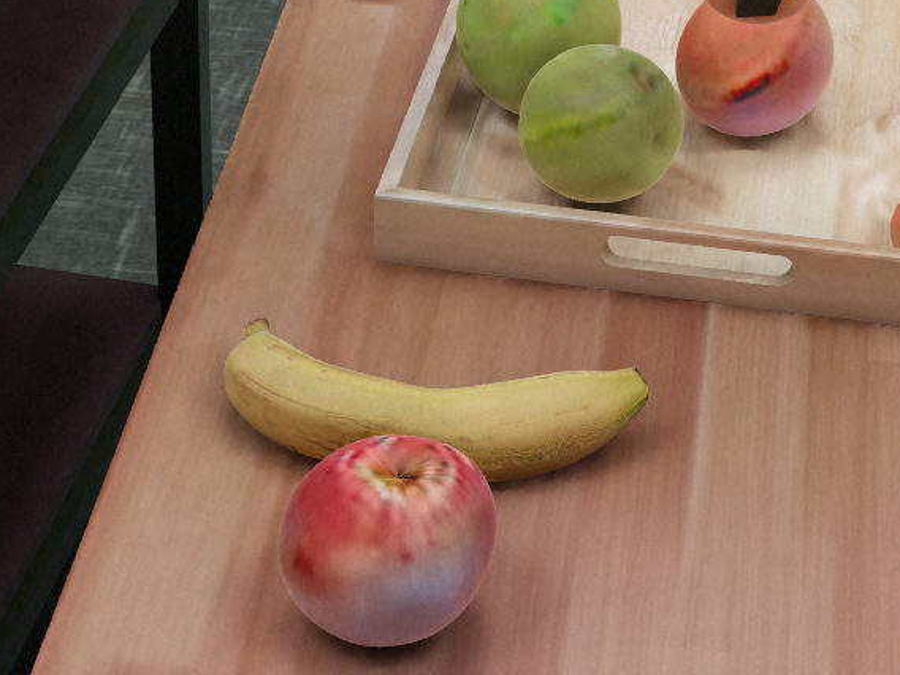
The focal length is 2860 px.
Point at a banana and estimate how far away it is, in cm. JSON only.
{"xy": [293, 396], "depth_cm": 113.7}
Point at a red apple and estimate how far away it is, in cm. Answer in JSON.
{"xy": [396, 560], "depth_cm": 101.9}
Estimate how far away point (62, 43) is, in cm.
159.0
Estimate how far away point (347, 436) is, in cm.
113.3
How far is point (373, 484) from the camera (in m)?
1.031
